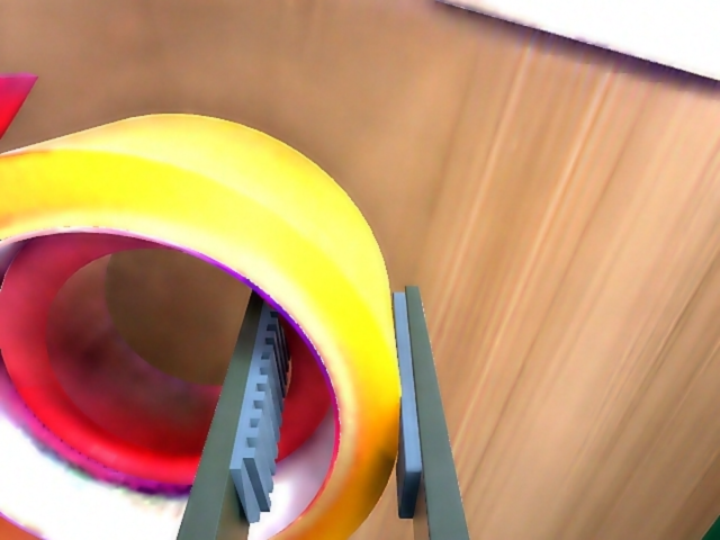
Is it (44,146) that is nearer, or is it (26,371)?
(44,146)

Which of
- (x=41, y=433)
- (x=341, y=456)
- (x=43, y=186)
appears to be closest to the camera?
(x=43, y=186)

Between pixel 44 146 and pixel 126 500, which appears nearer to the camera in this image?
pixel 44 146

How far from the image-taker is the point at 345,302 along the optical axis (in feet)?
0.29

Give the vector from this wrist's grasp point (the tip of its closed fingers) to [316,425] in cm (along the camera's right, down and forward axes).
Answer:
(-0.6, 2.8, 0.1)

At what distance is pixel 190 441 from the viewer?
0.14 m

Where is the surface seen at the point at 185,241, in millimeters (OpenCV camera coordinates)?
(-30, -5, 84)

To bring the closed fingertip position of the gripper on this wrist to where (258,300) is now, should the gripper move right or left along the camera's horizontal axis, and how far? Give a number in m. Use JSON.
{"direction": "left", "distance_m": 0.018}

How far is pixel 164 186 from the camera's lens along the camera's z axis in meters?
0.08

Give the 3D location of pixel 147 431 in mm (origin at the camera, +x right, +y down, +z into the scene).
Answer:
(-60, 46, 138)

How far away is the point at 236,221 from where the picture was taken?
83 mm

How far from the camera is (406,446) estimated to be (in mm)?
90

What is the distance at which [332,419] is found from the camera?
0.12m

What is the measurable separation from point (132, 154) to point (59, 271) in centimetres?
4.9

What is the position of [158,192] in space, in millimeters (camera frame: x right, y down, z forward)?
(-34, -13, 81)

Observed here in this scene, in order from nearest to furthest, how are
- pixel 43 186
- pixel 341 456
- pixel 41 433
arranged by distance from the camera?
pixel 43 186, pixel 341 456, pixel 41 433

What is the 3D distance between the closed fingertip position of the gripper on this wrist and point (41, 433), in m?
0.08

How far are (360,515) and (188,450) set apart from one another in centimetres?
5.4

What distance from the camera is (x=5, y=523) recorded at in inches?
4.45

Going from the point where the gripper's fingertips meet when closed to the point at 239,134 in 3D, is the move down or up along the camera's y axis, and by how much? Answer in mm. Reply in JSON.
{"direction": "up", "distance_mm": 45}

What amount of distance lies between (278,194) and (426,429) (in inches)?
2.06

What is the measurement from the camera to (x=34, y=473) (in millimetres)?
122

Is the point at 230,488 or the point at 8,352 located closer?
the point at 230,488

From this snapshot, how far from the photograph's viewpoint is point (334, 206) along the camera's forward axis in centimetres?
11.2

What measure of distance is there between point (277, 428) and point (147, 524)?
0.160 feet
